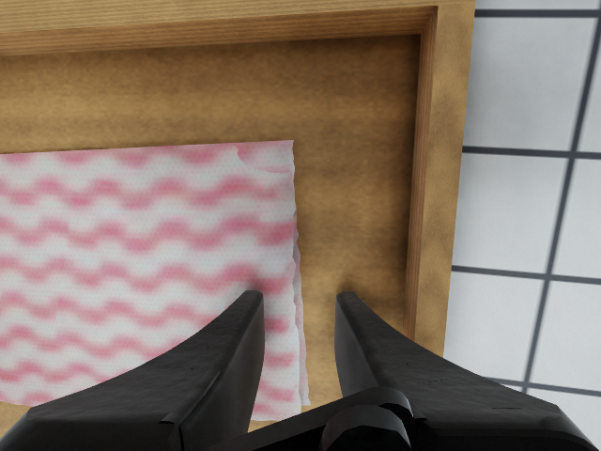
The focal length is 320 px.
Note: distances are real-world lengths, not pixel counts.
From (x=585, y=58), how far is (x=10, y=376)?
8.98 inches

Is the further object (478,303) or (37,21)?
(478,303)

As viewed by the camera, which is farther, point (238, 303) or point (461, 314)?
point (461, 314)

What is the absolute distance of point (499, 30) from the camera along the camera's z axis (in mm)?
94

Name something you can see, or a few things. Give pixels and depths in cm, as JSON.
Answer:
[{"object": "wooden tray wall", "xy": [421, 318], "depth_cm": 8.8}]

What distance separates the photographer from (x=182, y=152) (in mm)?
103

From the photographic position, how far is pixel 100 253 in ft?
0.368

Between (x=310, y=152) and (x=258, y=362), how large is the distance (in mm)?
65

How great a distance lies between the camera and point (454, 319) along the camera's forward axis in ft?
0.369

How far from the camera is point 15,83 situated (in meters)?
0.108

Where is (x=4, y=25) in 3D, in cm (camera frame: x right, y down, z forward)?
(-8.1, -5.4, 8.8)

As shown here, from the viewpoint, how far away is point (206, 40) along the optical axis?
0.310 feet

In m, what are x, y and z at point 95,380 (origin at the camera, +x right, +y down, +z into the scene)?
(-0.078, 0.059, 0.123)

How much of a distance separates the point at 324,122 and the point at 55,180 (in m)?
0.094

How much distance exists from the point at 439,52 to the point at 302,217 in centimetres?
5.8

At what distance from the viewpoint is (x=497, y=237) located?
0.105 metres

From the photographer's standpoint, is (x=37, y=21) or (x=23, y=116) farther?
(x=23, y=116)

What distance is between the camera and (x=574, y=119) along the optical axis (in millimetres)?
96
